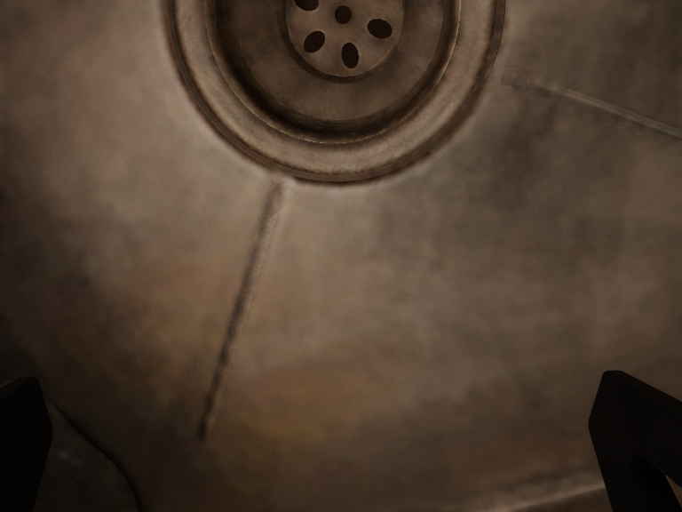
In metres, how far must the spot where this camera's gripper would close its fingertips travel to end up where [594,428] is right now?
0.050

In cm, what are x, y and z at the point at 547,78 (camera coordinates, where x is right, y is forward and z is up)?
(6.6, 19.5, 5.7)

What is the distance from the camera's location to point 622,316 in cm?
21.4

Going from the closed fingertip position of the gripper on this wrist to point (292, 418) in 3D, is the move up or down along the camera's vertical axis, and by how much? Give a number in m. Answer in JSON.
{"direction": "down", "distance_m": 0.042}

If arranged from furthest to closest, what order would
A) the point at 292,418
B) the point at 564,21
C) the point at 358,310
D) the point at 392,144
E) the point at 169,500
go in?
1. the point at 169,500
2. the point at 292,418
3. the point at 358,310
4. the point at 392,144
5. the point at 564,21

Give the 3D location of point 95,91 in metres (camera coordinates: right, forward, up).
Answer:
(-0.089, 0.222, 0.060)

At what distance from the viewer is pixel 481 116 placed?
0.203 m

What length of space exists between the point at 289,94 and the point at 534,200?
0.096 metres

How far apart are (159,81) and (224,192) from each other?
45 millimetres

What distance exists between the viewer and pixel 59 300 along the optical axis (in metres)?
0.255

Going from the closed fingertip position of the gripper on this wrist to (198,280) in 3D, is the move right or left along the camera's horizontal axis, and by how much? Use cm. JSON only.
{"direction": "left", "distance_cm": 5.4}

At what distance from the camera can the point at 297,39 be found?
232 mm

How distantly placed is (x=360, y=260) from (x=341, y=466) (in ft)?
0.302

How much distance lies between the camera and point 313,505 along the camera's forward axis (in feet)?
0.876

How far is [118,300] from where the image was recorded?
25.1cm

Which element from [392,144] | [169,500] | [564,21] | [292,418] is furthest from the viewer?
[169,500]

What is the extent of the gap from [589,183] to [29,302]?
0.224 m

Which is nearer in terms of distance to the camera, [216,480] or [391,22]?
[391,22]

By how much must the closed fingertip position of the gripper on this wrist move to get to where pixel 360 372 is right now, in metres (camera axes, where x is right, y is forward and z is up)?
(0.010, 0.131, -0.020)

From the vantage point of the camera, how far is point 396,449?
0.250m

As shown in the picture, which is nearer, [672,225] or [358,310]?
[672,225]

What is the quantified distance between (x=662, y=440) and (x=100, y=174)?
8.16 inches

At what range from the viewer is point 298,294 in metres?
0.237

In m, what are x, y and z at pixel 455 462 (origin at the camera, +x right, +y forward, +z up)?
(0.046, 0.246, -0.083)

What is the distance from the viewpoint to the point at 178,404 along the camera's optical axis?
26.4 centimetres

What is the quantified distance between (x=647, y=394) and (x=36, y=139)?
22.2 cm

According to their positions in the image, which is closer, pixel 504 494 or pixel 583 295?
pixel 583 295
